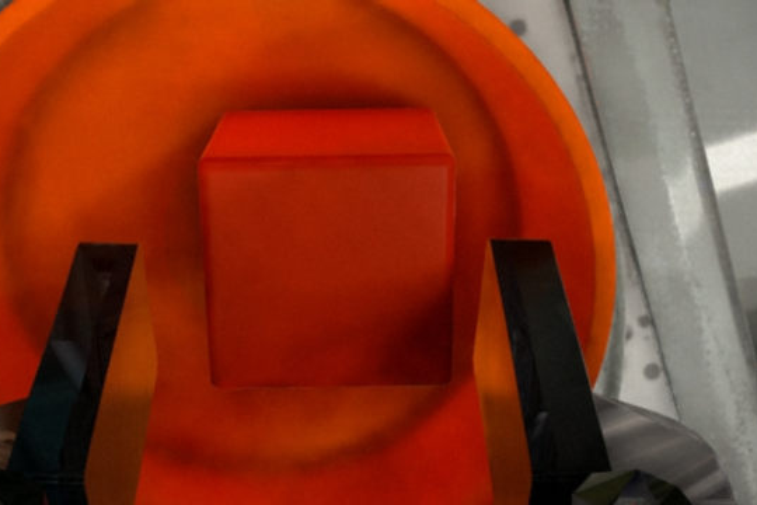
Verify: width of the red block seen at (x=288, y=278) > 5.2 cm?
no

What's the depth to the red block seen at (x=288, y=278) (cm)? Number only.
12.5

